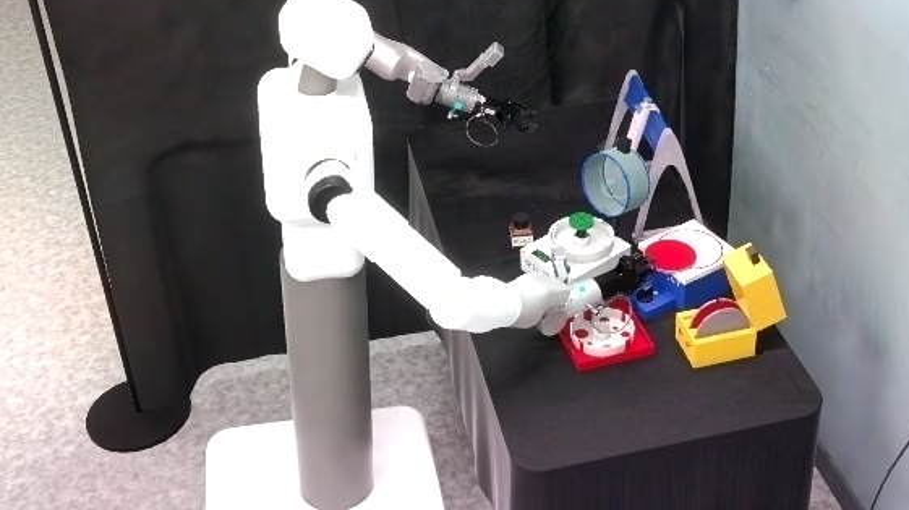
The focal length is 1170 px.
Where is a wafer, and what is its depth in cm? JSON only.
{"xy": [725, 318], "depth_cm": 223.1}
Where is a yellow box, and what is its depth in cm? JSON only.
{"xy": [759, 295], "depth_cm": 220.3}
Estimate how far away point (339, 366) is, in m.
2.39
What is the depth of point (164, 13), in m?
2.75
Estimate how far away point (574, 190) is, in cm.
279.2
